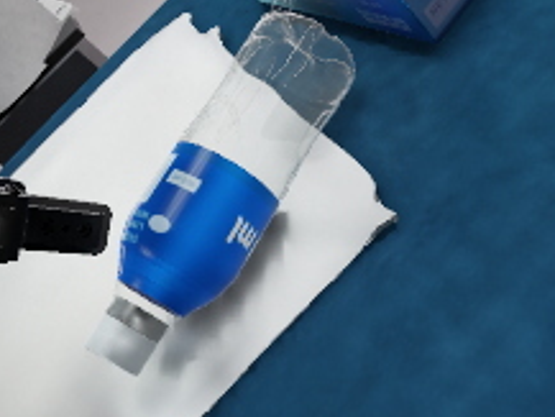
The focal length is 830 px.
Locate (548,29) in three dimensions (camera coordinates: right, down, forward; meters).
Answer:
(0.134, -0.088, 0.395)

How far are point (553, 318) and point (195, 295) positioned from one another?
17.7cm

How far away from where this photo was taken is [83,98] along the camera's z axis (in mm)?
733

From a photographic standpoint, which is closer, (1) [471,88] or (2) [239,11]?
(1) [471,88]

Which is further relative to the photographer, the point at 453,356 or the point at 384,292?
the point at 384,292

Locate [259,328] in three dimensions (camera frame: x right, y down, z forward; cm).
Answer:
(-0.8, 5.8, 40.5)

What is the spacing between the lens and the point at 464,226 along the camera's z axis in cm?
35.9

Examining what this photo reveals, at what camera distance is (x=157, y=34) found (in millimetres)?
701

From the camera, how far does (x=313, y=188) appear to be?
440 mm

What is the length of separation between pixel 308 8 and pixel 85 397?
28.1cm

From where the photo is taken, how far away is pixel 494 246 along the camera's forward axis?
0.342 m

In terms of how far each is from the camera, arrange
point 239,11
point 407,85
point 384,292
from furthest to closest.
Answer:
point 239,11
point 407,85
point 384,292

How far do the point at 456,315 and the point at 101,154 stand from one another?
0.365 meters

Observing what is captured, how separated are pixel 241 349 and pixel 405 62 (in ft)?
0.595

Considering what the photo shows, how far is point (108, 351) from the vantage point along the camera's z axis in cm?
40.2

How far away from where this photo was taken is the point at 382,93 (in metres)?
0.454

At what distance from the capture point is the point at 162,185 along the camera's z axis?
414mm
